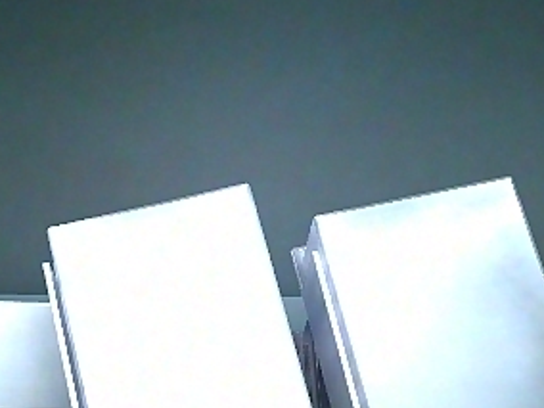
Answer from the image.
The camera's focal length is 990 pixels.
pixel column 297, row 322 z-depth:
396 millimeters
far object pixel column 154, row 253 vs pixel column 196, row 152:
Pixel column 196, row 152
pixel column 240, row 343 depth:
230 millimeters
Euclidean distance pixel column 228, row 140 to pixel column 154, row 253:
205 millimeters
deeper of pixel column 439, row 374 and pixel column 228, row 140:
Pixel column 228, row 140
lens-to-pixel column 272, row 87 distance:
449 millimeters
